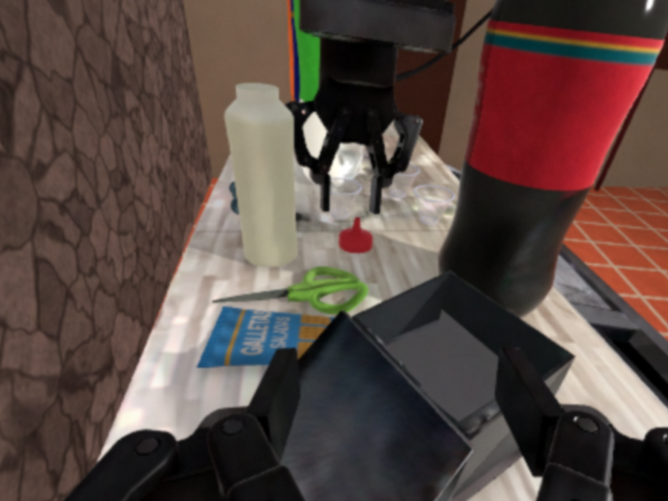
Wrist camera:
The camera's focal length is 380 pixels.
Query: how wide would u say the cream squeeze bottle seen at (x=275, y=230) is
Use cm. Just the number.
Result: 5.1
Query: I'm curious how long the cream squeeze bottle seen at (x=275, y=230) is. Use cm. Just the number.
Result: 16.4
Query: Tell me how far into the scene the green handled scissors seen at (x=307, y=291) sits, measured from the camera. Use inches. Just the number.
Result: 13.6
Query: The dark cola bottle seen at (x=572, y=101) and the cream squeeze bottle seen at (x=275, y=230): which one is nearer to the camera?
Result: dark cola bottle
